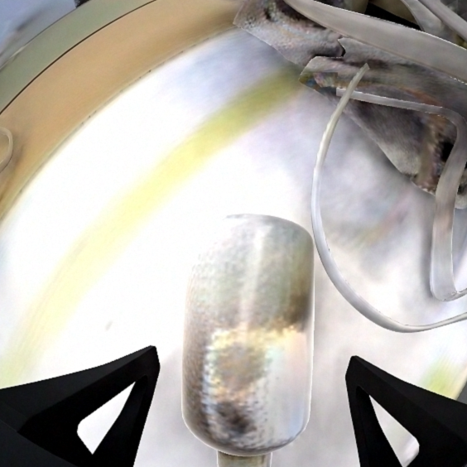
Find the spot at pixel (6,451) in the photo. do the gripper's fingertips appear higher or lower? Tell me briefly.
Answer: In the photo, the gripper's fingertips appear higher than the spot at pixel (6,451).
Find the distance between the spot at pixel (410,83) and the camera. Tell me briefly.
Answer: Its depth is about 13.3 centimetres.
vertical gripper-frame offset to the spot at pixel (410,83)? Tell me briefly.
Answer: Target offset 16.0 centimetres up.
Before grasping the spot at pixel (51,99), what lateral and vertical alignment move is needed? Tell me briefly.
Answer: 26.7 centimetres left and 21.0 centimetres up, then it's aligned.
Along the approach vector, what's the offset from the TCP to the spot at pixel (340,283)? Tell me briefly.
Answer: Something like 1.5 centimetres.
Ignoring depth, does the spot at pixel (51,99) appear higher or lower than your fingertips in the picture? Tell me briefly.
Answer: The spot at pixel (51,99) is higher in the picture.
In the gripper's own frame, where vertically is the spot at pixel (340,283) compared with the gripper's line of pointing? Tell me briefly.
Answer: I'd say 3.4 centimetres up.
